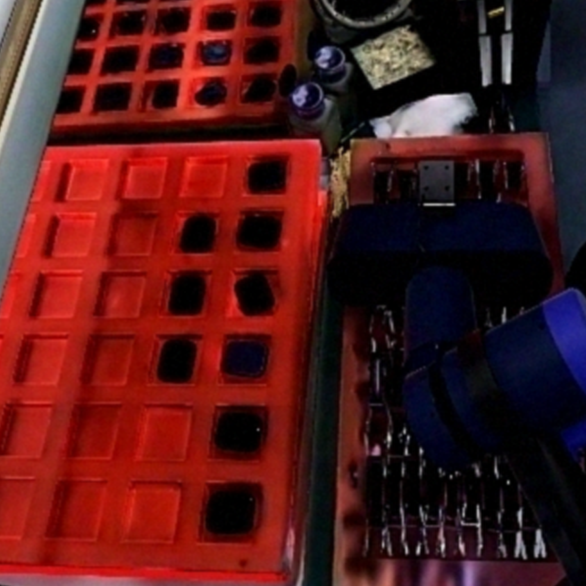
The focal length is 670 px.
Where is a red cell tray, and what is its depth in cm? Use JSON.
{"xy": [50, 470], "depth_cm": 60.9}
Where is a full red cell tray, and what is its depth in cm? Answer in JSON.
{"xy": [240, 70], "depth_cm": 93.0}
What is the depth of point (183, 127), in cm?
91.9
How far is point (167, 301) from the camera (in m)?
0.684
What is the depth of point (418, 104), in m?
0.884
